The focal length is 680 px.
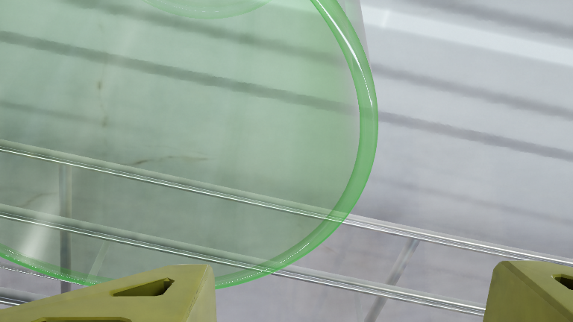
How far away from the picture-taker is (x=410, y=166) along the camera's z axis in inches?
9.05

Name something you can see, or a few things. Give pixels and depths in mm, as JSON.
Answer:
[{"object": "metal wire dish rack", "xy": [330, 277], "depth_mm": 182}]

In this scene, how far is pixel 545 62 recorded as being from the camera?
19.8 cm

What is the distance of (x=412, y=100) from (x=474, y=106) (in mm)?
19

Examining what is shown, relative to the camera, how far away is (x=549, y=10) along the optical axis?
18.6 centimetres

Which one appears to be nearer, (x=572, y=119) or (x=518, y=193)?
(x=572, y=119)

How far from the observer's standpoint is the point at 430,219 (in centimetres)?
24.7

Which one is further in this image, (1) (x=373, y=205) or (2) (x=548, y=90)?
(1) (x=373, y=205)

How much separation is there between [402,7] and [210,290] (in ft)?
0.414

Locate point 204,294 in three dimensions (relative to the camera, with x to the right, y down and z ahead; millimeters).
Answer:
(-10, 16, 80)

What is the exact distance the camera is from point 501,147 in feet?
0.726

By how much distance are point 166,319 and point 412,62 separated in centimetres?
15.0

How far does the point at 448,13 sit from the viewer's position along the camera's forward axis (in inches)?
7.45

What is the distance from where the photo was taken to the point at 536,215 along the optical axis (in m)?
0.242

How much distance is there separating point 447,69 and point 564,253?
99mm

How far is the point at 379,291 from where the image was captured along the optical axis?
184mm

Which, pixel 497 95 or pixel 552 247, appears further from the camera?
pixel 552 247

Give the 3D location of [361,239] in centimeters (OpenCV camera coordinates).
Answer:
(2.9, 3.0, 25.8)
